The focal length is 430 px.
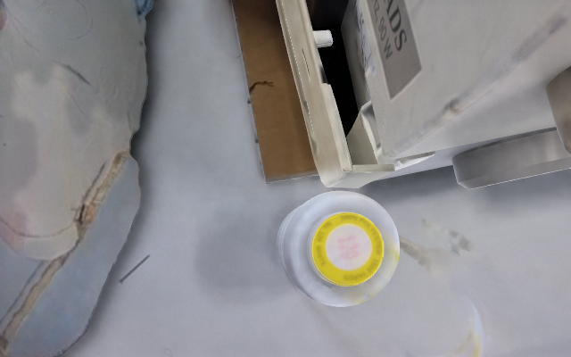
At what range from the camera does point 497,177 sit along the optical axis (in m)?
0.186

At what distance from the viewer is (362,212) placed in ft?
0.551

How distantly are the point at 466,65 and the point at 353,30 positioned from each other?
5.49 inches

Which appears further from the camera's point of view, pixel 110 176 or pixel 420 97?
pixel 110 176

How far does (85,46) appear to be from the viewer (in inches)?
10.16

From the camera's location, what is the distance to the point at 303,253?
0.540 ft

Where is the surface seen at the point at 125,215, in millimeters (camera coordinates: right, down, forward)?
(-95, 22, 252)

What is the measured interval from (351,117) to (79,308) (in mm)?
193

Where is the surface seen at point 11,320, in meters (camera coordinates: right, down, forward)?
(-0.154, 0.080, 0.239)

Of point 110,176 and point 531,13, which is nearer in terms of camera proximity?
point 531,13

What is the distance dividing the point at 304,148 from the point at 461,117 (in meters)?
0.158

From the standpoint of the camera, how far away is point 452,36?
0.106 m

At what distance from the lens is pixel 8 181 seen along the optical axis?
9.75 inches

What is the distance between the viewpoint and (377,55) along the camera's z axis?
0.505ft

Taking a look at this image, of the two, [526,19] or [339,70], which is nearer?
[526,19]

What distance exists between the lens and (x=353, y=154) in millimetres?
244

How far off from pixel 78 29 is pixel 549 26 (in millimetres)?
260
